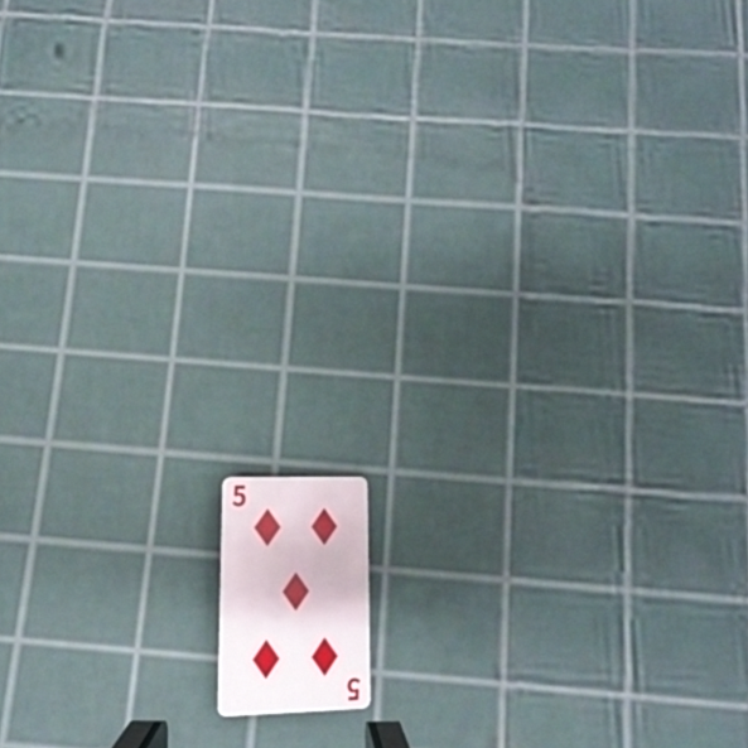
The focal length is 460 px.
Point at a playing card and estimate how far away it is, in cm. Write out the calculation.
Location: (297, 645)
Opposite edges: (294, 476), (294, 712)
Size in pixels = 712 − 476 = 236 px
True size ≈ 8.7 cm
Depth = focal length × true size ÷ size in pixels = 460 × 8.7 ÷ 236 = 17.0 cm
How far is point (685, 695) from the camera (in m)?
0.173
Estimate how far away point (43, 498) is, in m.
0.185
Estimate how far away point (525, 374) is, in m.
0.188
